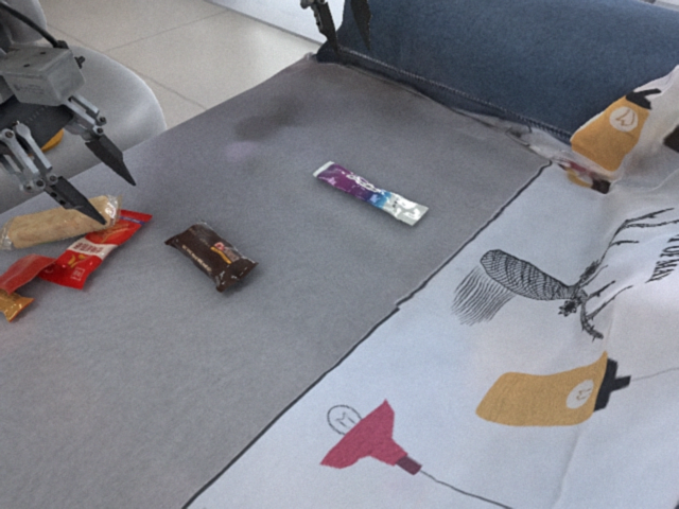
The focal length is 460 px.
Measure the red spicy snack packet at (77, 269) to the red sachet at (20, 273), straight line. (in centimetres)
~5.4 cm.
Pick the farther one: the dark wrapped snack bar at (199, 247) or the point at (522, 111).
The point at (522, 111).
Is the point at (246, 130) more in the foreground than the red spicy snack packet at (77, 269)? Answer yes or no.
No.
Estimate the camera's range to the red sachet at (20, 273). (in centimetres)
~49.0 cm.
